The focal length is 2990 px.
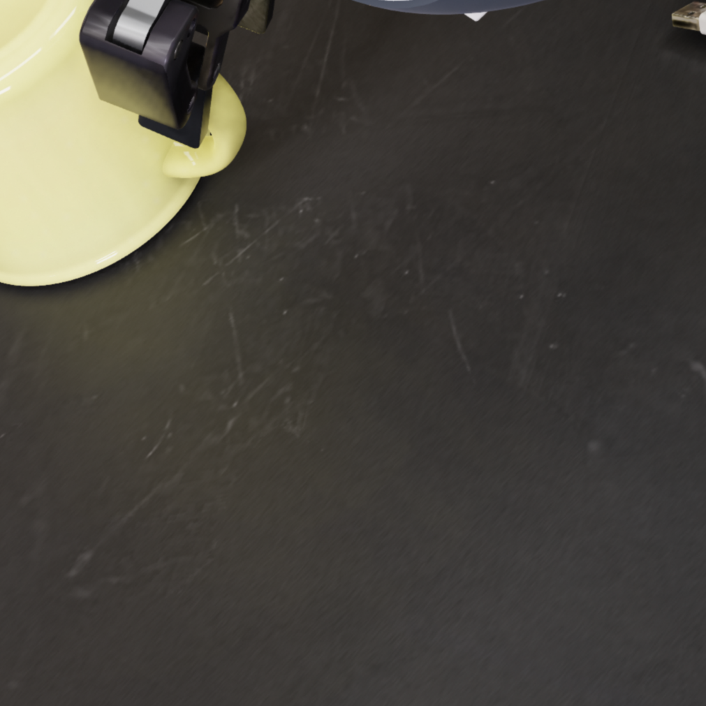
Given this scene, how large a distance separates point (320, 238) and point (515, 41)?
0.308 feet

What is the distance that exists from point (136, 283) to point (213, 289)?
0.099 feet

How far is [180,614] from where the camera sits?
86.6 cm

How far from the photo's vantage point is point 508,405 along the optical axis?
87.0 centimetres

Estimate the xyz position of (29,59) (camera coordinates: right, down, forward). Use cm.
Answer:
(-10.0, -9.1, 92.2)

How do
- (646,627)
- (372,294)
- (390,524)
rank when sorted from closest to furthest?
(646,627), (390,524), (372,294)

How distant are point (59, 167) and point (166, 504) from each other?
4.74 inches

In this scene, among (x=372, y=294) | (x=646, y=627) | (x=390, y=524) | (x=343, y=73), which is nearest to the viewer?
(x=646, y=627)

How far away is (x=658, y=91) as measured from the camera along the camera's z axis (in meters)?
0.931

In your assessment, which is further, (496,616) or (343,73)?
(343,73)

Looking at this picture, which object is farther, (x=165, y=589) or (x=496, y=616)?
(x=165, y=589)

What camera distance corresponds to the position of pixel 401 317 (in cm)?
91.0

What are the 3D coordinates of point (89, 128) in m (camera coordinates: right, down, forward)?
(-0.083, -0.071, 0.942)

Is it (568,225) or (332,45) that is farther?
(332,45)

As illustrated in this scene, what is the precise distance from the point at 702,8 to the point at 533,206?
85mm

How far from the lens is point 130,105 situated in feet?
2.851

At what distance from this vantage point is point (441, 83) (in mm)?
972

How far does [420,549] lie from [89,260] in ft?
0.602

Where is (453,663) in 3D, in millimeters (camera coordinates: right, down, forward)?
(27, 85, 817)

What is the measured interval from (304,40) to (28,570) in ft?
0.722

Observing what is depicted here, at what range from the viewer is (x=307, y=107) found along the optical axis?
98.9 centimetres

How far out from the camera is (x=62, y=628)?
88.0 centimetres

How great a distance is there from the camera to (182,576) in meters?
0.875
